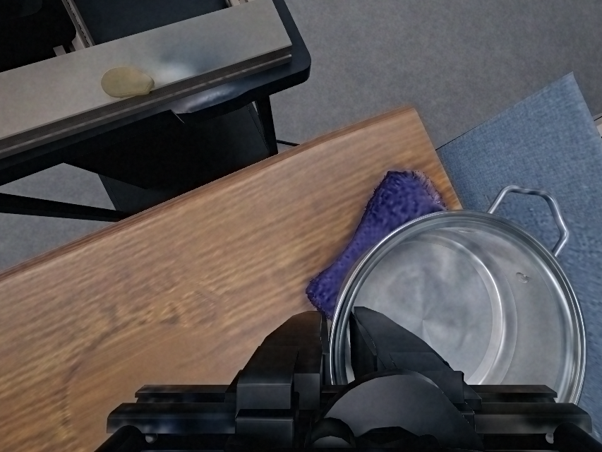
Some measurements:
Query: Can you tell me which is farther away, pixel x=565, y=385 or pixel x=424, y=178?
Result: pixel x=424, y=178
Query: Can you tell me which is farther away, pixel x=67, y=41 or pixel x=90, y=409?
Result: pixel x=67, y=41
Query: I'd like the distance from the camera to pixel x=165, y=245. [mm] Just the number.
Result: 158
Query: Say whether pixel x=395, y=158 is located less than 300 millimetres from the camera that shot this. Yes or no?
Result: yes
Query: How far back from the lens is pixel x=46, y=10, in mm? Just the number.
Result: 161
Query: how far is pixel x=165, y=245 from pixel x=565, y=385 in real life
[mm] Just the number.
Result: 210
